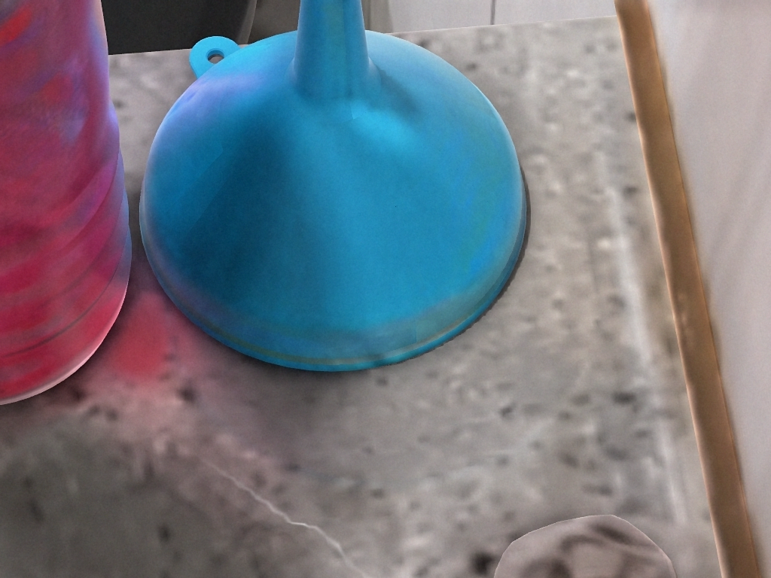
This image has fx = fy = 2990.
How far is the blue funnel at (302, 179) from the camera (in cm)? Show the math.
Actual size ≈ 7.3 cm
Edge pixels: (182, 94), (484, 310)
Apparent size = √((484 − 182)² + (310 − 94)²) = 371 px
Depth = focal length × actual size / apparent size = 2990 × 7.3 / 371 = 58.8 cm
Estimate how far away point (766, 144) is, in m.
0.509
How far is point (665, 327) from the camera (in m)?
0.586
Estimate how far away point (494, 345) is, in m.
0.583
